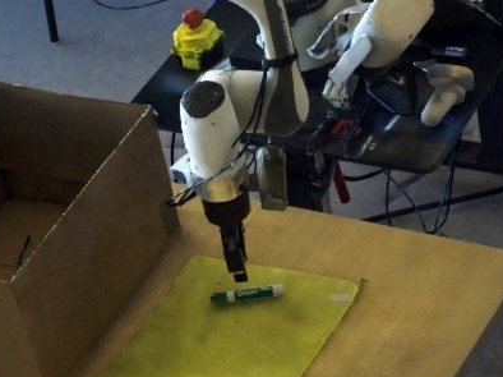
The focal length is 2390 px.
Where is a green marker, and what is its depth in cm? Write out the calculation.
Location: (253, 293)
Opposite edges: (227, 297), (283, 289)
Apparent span = √((283 − 227)² + (297 − 289)²) = 57 px
Actual span ≈ 9.1 cm
Depth = focal length × actual span ÷ apparent span = 2390 × 9.1 ÷ 57 = 381.6 cm
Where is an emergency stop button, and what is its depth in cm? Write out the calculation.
Location: (202, 36)
Opposite edges: (180, 66), (214, 20)
Apparent span = √((214 − 180)² + (66 − 20)²) = 57 px
Actual span ≈ 10.2 cm
Depth = focal length × actual span ÷ apparent span = 2390 × 10.2 ÷ 57 = 427.7 cm
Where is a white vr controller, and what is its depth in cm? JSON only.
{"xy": [446, 77], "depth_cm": 413.0}
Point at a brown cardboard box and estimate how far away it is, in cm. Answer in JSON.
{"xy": [38, 160], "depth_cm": 409.2}
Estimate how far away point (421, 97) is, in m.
4.13
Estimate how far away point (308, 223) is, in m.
4.01
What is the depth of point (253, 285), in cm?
390.3
